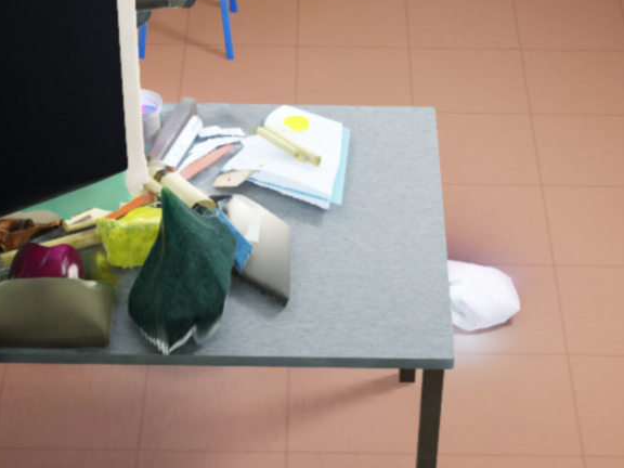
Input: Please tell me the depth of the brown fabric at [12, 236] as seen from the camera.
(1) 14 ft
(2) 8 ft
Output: (1) 14 ft
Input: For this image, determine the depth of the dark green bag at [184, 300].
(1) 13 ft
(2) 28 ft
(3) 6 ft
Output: (1) 13 ft
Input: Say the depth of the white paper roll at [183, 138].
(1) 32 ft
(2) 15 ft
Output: (2) 15 ft
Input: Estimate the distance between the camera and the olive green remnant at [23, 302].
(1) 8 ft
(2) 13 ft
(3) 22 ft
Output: (2) 13 ft
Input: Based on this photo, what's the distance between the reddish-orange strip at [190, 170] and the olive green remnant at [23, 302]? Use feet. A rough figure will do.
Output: 2 ft
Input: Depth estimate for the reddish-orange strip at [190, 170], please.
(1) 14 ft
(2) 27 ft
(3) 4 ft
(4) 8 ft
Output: (1) 14 ft
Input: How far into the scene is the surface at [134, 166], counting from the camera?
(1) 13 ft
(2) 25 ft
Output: (1) 13 ft
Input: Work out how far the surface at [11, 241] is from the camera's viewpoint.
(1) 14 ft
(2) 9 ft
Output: (1) 14 ft
